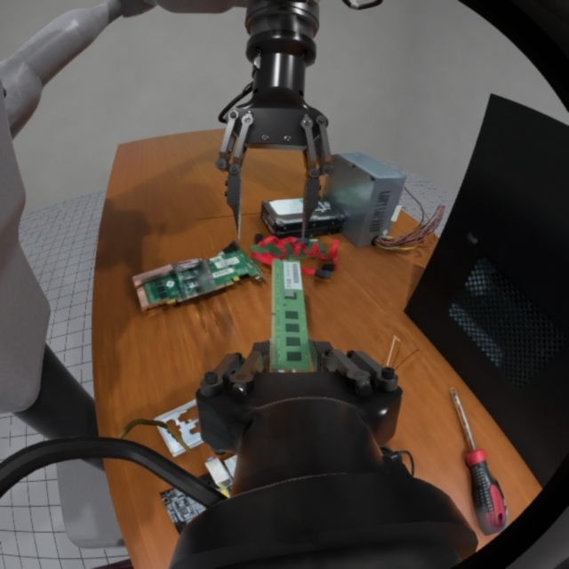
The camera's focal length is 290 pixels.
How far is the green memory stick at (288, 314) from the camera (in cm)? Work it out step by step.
Actual size ≈ 3.0 cm
Endpoints: (271, 314), (305, 314)
Size in pixels = 305 - 271 = 34 px
Distance from the camera = focal length · actual size / size in pixels = 290 · 3.0 / 34 = 25.6 cm
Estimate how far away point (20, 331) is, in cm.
22.9
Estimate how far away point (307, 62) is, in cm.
21.5
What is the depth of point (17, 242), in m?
0.249
